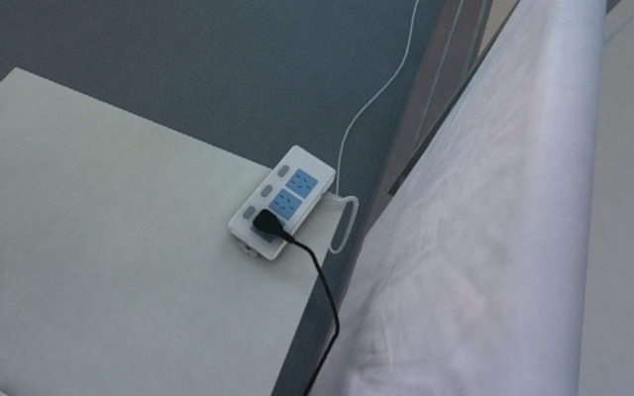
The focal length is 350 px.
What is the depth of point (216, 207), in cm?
52.9
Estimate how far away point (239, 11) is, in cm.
170.0
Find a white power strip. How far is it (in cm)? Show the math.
Location: (287, 191)
Edge pixels: (258, 187), (302, 220)
Apparent size = √((302 - 258)² + (220 - 187)²) = 55 px
True size ≈ 8.2 cm
Depth = focal length · true size / apparent size = 350 · 8.2 / 55 = 52.2 cm
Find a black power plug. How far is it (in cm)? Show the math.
Location: (269, 224)
Edge pixels: (256, 215), (293, 241)
Apparent size = √((293 - 256)² + (241 - 215)²) = 45 px
True size ≈ 6.1 cm
Depth = focal length · true size / apparent size = 350 · 6.1 / 45 = 47.4 cm
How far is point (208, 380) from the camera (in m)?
0.441
